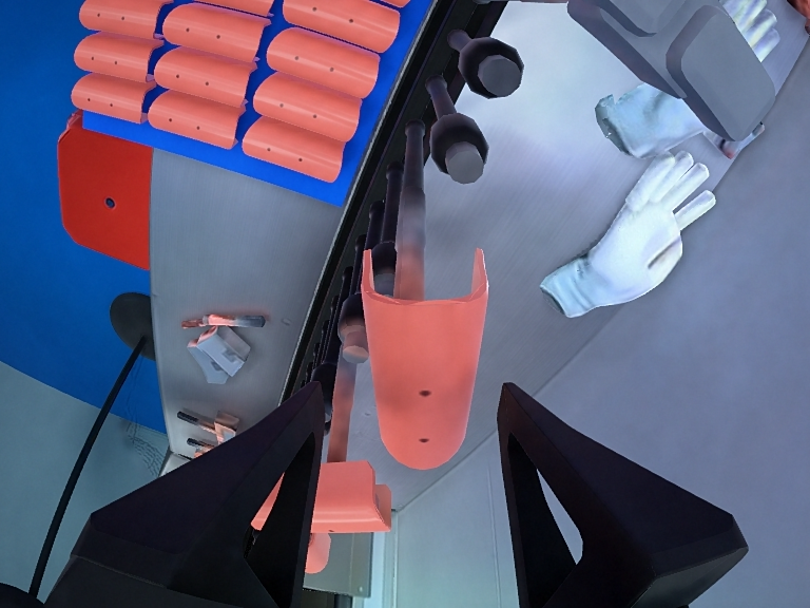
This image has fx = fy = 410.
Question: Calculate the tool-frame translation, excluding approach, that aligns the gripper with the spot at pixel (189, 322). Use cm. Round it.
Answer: The in-plane displacement from the gripper axis to the spot at pixel (189, 322) amounts to 26 centimeters to the left and 15 centimeters down.

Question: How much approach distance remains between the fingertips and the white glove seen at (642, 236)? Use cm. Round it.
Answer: 22 centimeters forward.

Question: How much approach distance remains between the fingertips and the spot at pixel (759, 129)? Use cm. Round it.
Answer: 20 centimeters forward.

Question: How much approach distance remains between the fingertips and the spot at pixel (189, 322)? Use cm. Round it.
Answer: 28 centimeters forward.

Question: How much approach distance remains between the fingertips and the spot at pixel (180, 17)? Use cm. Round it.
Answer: 18 centimeters forward.

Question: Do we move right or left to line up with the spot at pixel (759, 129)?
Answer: The answer is right.

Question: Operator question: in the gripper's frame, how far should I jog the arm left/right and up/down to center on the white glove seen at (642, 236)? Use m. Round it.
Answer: It's 0.21 meters to the right and 0.02 meters down in the gripper's frame.

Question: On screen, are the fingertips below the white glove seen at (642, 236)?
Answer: Yes.

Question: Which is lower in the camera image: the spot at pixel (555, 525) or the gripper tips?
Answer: The spot at pixel (555, 525) is lower in the camera image.

